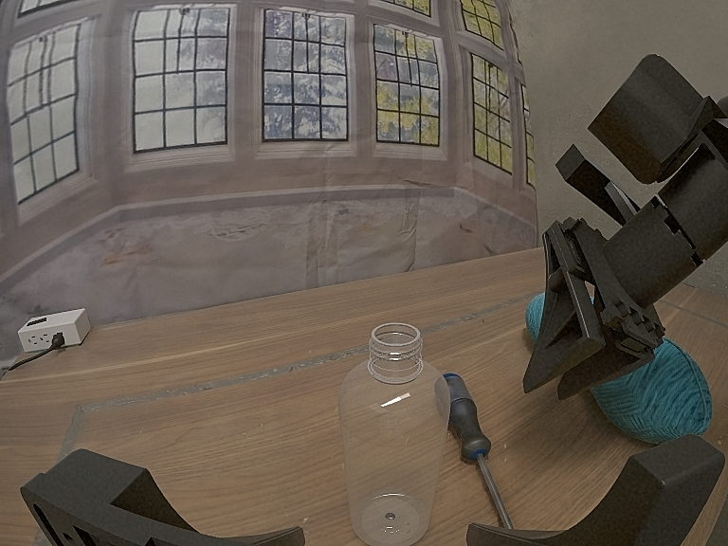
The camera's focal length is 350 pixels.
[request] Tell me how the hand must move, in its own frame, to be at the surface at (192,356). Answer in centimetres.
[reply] left by 27.4, down by 5.0, forward by 32.1
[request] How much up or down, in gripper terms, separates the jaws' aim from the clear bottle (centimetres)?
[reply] up by 4.6
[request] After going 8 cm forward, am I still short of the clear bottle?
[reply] No.
